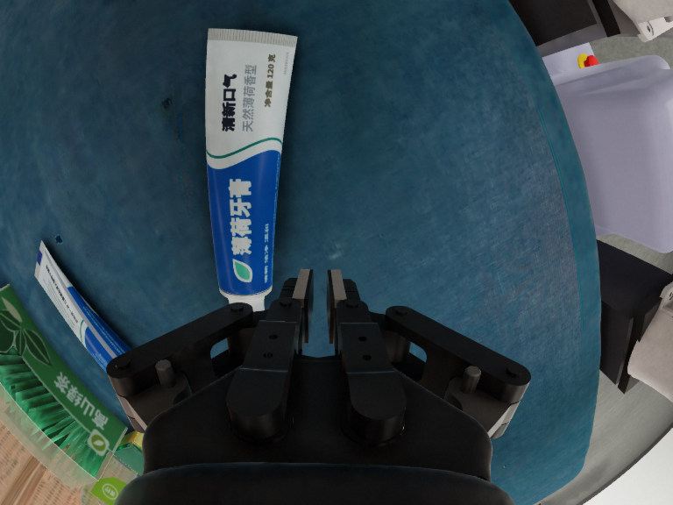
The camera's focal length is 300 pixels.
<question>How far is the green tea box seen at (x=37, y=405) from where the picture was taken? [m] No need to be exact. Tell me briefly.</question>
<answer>The depth is 0.18m.</answer>
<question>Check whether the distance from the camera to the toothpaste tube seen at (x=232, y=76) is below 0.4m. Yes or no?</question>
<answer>Yes.</answer>
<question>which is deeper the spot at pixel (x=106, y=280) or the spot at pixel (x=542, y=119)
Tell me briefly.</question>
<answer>I'd go with the spot at pixel (x=106, y=280).</answer>
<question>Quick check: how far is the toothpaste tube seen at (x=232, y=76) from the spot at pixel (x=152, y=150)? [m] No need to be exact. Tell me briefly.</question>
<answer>Close to 0.09m.</answer>
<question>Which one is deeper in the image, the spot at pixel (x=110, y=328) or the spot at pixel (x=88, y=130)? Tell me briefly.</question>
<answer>the spot at pixel (x=110, y=328)</answer>
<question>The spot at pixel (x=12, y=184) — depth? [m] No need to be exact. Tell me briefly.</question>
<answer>The camera is 0.18m from the spot at pixel (x=12, y=184).</answer>
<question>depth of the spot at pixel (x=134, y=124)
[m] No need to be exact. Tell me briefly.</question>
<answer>Its depth is about 0.18m.</answer>
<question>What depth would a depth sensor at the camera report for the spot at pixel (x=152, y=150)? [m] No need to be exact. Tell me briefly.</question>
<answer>Estimated at 0.18m.</answer>
